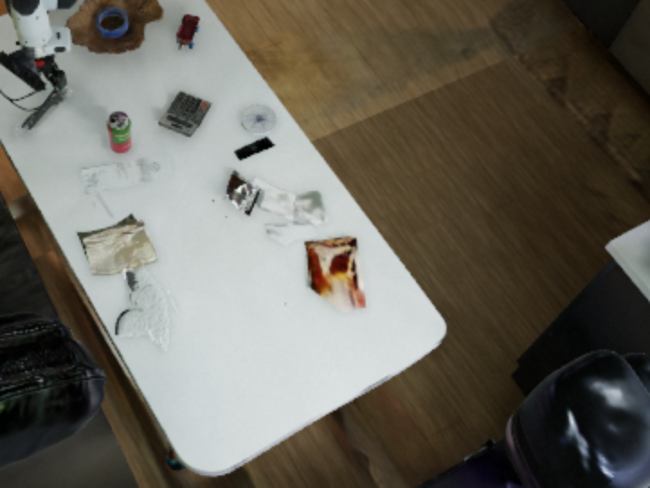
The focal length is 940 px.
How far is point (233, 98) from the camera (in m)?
2.715
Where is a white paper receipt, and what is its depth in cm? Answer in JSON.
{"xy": [144, 166], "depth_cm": 259.2}
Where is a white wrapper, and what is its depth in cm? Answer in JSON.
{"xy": [310, 198], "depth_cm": 254.9}
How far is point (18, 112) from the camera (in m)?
2.669
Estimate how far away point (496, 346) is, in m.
3.159
